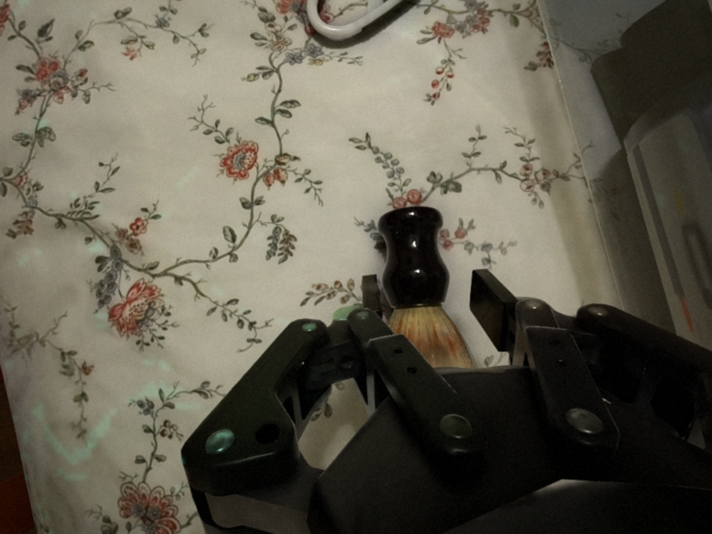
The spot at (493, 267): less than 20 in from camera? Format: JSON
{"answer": true}

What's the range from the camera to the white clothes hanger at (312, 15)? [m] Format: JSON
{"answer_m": 0.229}

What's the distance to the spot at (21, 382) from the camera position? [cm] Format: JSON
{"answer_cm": 21.6}

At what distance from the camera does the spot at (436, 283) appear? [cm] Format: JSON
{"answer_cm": 17.7}

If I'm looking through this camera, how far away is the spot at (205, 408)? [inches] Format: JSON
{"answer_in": 7.8}

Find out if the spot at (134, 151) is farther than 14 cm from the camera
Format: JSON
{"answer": true}

